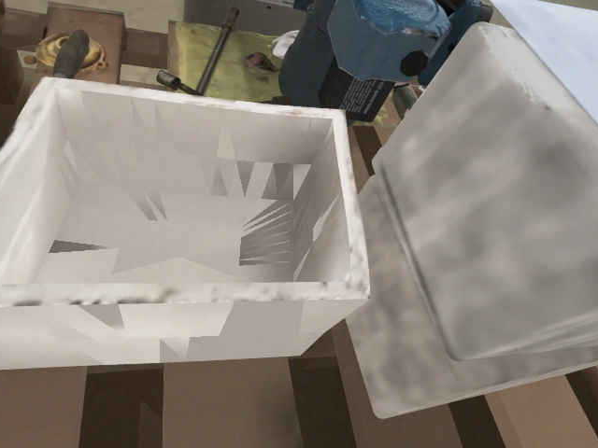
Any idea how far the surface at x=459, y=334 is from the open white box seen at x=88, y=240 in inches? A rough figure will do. 12 inches
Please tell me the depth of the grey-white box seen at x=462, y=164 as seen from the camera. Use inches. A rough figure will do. 9 inches
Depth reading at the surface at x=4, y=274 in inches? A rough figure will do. 10 inches
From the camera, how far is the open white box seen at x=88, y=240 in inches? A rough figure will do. 13 inches
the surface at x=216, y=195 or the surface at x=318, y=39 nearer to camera The surface at x=216, y=195
